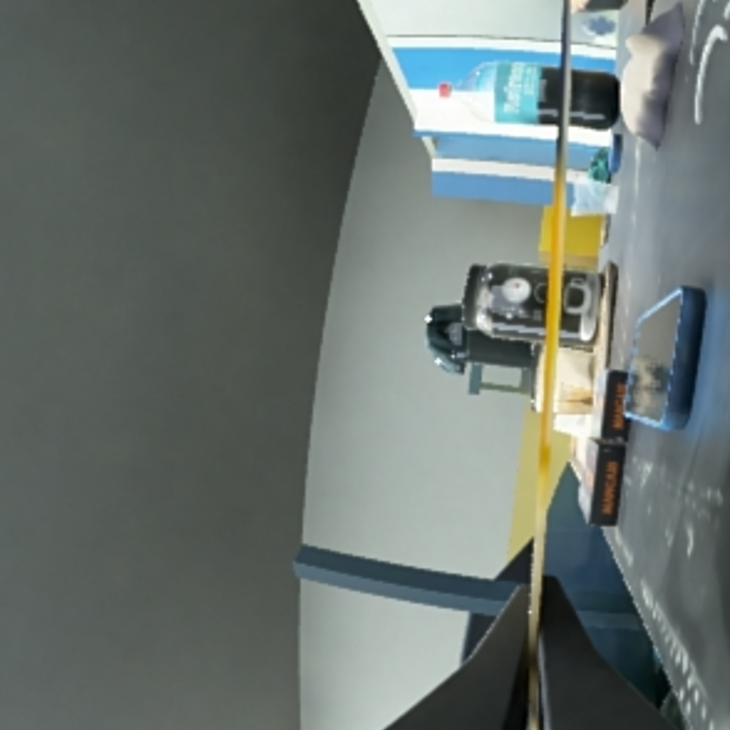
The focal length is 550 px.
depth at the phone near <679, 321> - 24.6 centimeters
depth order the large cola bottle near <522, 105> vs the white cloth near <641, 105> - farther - the large cola bottle
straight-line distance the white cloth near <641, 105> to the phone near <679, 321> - 25.2 centimeters
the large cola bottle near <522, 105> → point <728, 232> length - 72.3 centimeters
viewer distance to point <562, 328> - 66.2 centimeters
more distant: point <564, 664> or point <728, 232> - point <728, 232>
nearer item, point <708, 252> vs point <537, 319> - point <708, 252>
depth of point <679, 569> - 21.9 centimeters
